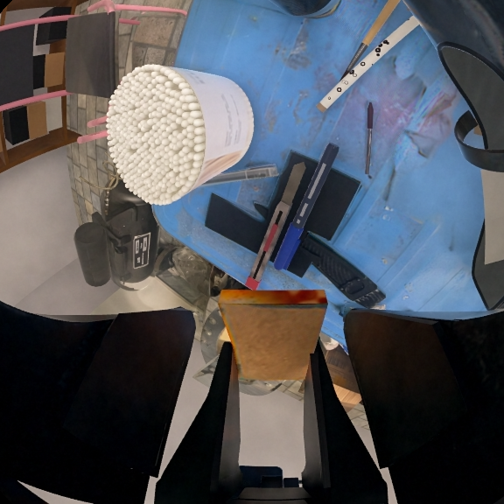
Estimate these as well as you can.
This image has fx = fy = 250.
Which side would I find the paint brush at (368, 36) on relative to my fingers, left or right? Use a full sentence.

The side of the gripper that the paint brush at (368, 36) is on is the right.

how far is the black brush at (354, 284) in front of gripper along the direction its pointing
[cm] Use a full sentence.

The gripper's remaining advance to be level with the black brush at (354, 284) is 9.5 centimeters.

Tool tip moves 9 centimeters along its heading. Still short of the light grey rectangle at (498, 189) afterwards?

No

Whether the black brush at (354, 284) is to the gripper's right.

Yes

The light grey rectangle at (498, 189) left of the gripper?

No

Can you tell which is nearer the fingertips, the point at (492, 211) or the point at (318, 229)? Use a full sentence.

Between the point at (492, 211) and the point at (318, 229), my fingertips are closest to the point at (318, 229).

Looking down from my wrist, is the point at (213, 97) off to my left?

Yes

